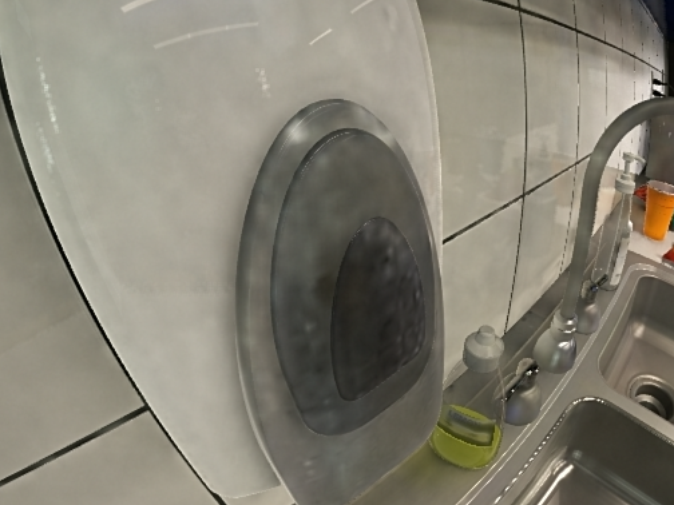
Estimate depth: pixel column 207, row 445. I need it in cm.
10.1

Estimate depth: the dish soap bottle at column 463, row 397. I need it in cm.
27.2

Estimate depth: the dispenser at column 328, row 430. I need it in cm.
10.2

Estimate depth: pixel column 127, row 22. I need it in cm.
5.5

Estimate depth: the faucet spout at column 589, row 206. I need it in cm.
31.8

Estimate depth: pixel column 582, row 136. I need it in cm.
48.2

